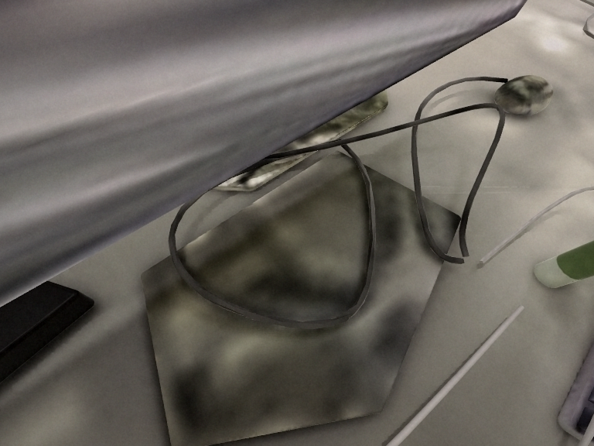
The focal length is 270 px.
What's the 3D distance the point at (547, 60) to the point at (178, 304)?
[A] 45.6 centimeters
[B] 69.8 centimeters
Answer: B
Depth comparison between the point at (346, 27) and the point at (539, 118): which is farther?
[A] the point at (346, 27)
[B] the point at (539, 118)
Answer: B
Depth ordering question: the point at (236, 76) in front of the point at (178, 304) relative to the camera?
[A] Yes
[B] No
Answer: A
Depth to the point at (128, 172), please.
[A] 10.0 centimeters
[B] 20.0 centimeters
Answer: A
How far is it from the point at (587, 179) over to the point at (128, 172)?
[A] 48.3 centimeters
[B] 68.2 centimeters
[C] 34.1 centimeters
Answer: A
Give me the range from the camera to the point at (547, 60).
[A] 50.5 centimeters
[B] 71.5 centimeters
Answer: A
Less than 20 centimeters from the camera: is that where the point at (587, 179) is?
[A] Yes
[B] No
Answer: B
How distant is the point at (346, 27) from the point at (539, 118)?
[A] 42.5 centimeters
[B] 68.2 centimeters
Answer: A
